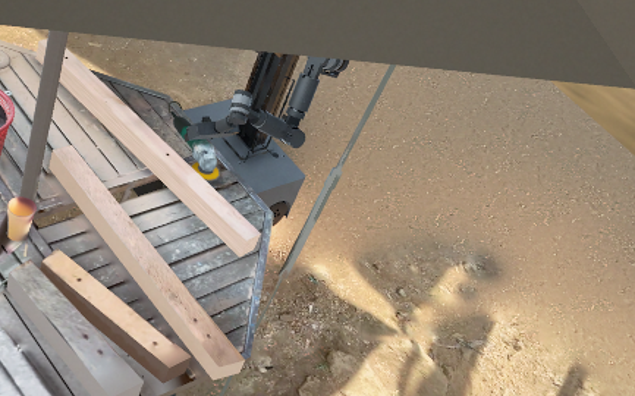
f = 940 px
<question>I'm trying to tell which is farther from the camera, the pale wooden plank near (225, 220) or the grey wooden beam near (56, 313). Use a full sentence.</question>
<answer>Comparing the pale wooden plank near (225, 220) with the grey wooden beam near (56, 313), the object at greater depth is the pale wooden plank.</answer>
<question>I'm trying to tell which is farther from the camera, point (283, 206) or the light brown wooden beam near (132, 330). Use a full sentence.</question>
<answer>Comparing point (283, 206) with the light brown wooden beam near (132, 330), the object at greater depth is point (283, 206).</answer>
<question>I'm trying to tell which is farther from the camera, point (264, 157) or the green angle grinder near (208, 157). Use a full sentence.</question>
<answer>Comparing point (264, 157) with the green angle grinder near (208, 157), the object at greater depth is point (264, 157).</answer>
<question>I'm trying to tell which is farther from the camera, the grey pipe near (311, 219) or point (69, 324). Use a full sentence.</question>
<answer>Comparing the grey pipe near (311, 219) with point (69, 324), the object at greater depth is the grey pipe near (311, 219).</answer>
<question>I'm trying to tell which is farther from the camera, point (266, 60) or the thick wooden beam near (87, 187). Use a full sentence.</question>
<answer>Comparing point (266, 60) with the thick wooden beam near (87, 187), the object at greater depth is point (266, 60).</answer>
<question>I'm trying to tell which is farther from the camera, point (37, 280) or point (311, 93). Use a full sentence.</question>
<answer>Comparing point (37, 280) with point (311, 93), the object at greater depth is point (311, 93).</answer>
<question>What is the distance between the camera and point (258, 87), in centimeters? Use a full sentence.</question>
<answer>In this image, the depth of point (258, 87) is roughly 390 cm.</answer>
